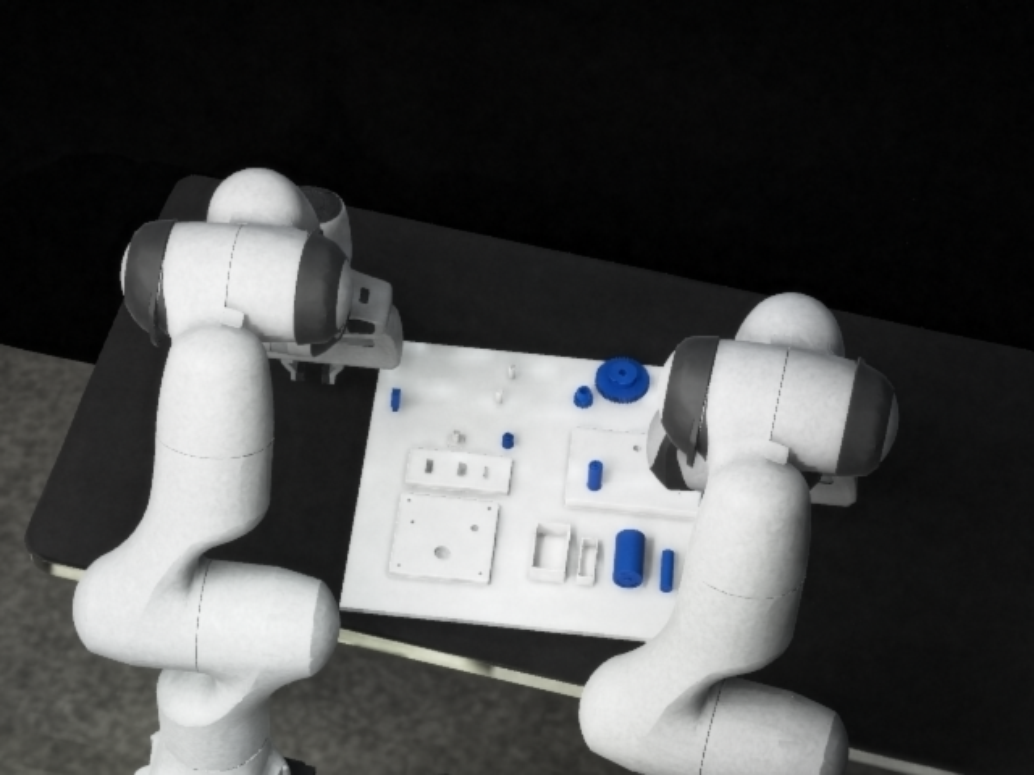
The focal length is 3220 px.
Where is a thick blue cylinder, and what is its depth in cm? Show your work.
Position in the image: (626, 540)
Opposite edges: (627, 587), (631, 529)
Size in the image = √((631 − 627)² + (587 − 529)²) = 58 px
Physical size ≈ 6.5 cm
Distance from the camera = focal length × physical size ÷ size in the image = 3220 × 6.5 ÷ 58 = 360.9 cm
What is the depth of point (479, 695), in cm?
440.8
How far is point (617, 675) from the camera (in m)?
3.012
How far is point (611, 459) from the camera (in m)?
3.639
